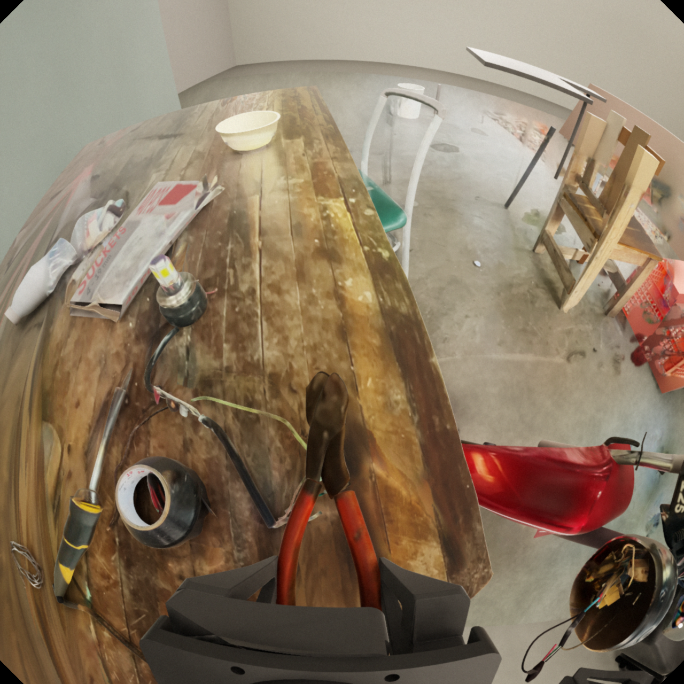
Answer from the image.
How far is the orange handled pliers located at <322, 422> from where the picture was taken? Don't use digits.
Answer:
One hundred eighty-eight millimetres.
Quick one: depth of the green chair located at <390, 211>? Don't use digits.
Answer:
One thousand eighty millimetres.
What is the range offset of the surface at <265, 301> behind the black tape roll located at <177, 486>? Don't use digits.
Answer:
One hundred forty-two millimetres.
distance camera the white plastic bottle located at <31, 294>
Don't use digits.
Answer:
Three hundred twenty millimetres.
